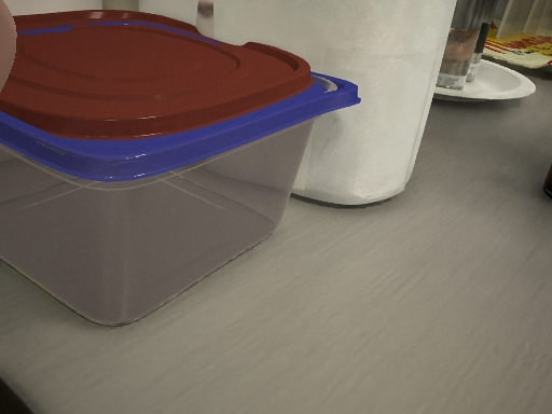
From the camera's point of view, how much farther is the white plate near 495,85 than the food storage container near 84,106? 45.4cm
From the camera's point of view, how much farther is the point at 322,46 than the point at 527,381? 6.9cm
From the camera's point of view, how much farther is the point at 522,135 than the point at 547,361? 27.6cm
